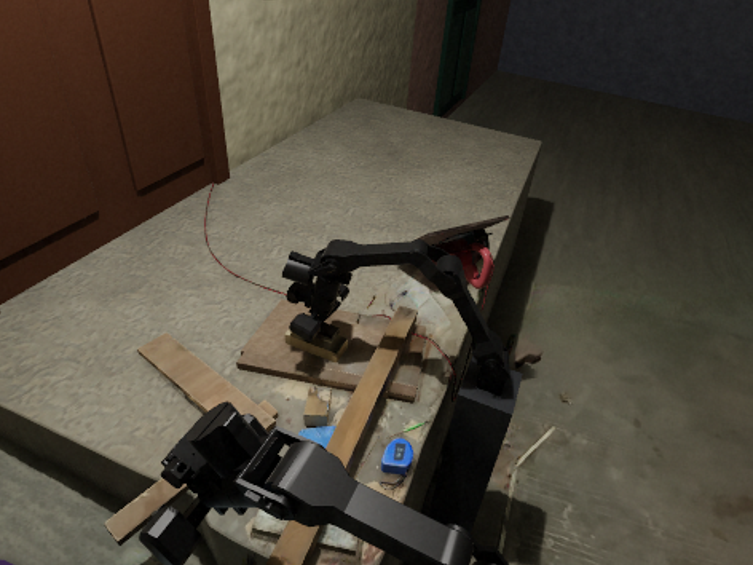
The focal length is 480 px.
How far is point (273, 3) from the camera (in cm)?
197.7
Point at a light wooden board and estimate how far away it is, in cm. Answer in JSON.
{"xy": [192, 367], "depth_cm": 114.4}
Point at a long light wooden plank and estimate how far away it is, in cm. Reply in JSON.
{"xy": [374, 377], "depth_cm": 112.7}
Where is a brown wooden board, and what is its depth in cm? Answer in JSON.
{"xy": [319, 374], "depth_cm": 117.0}
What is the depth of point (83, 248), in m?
1.455
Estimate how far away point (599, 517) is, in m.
1.746
